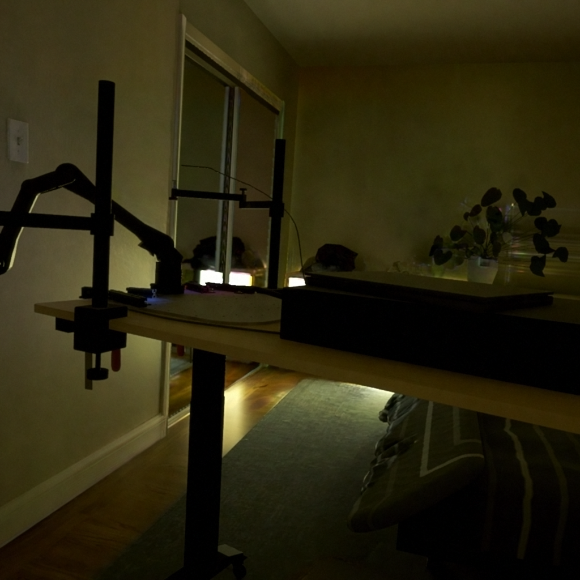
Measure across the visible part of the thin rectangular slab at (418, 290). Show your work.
Physical size ≈ 38.5 cm
Opposite edges: (305, 277), (545, 305)
Size in pixels = sqrt((545 - 305)^2 + (305 - 277)^2) = 242 px
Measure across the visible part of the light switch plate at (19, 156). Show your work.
Physical size ≈ 12.4 cm
Opposite edges: (18, 120), (18, 161)
Size in pixels = 161 - 120 = 41 px
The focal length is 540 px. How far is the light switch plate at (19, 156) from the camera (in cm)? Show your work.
Depth = focal length * physical size / size in pixels = 540 * 12.4 / 41 = 163.3 cm
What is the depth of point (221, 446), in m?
1.556
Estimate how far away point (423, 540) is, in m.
1.705
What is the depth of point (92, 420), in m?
2.208
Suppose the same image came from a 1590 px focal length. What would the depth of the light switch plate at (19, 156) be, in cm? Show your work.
Depth = focal length * physical size / size in pixels = 1590 * 12.4 / 41 = 480.9 cm
